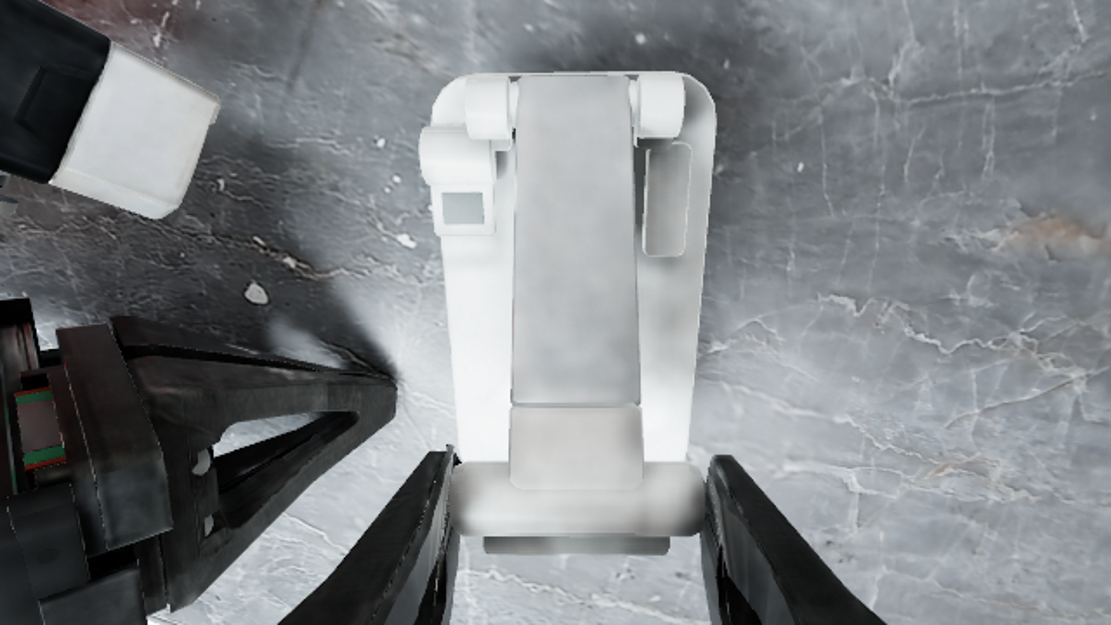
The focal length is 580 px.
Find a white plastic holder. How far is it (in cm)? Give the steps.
Pixel: (568, 158)
Endpoints: (568, 72), (568, 555)
Apparent size = 555 - 72 = 483 px
Physical size: about 9.4 cm
Depth = focal length * physical size / apparent size = 580 * 9.4 / 483 = 11.3 cm
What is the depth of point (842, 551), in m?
0.220
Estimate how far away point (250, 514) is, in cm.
16.7
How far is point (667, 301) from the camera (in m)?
0.147
